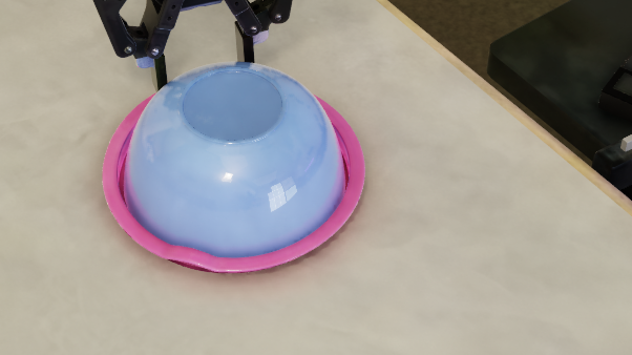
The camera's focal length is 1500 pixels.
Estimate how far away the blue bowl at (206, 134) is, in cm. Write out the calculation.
True size: about 14.2 cm
Edges: (125, 159), (343, 159)
Apparent size = 343 - 125 = 218 px
Depth = focal length * true size / apparent size = 1500 * 14.2 / 218 = 97.7 cm
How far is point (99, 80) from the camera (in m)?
1.088
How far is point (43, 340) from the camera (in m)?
0.924
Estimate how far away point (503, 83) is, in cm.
114.0
